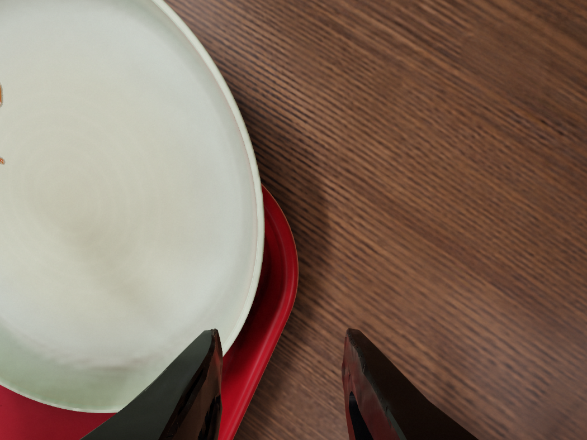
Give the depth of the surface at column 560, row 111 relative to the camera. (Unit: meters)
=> The depth of the surface at column 560, row 111 is 0.153 meters.
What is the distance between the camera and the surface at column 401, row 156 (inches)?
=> The distance between the lens and the surface at column 401, row 156 is 6.4 inches.
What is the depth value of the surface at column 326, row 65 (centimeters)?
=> From the viewpoint of this photo, the surface at column 326, row 65 is 16.2 centimeters away.
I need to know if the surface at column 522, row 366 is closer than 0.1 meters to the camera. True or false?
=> False.
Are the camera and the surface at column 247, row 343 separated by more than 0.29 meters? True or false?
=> False.
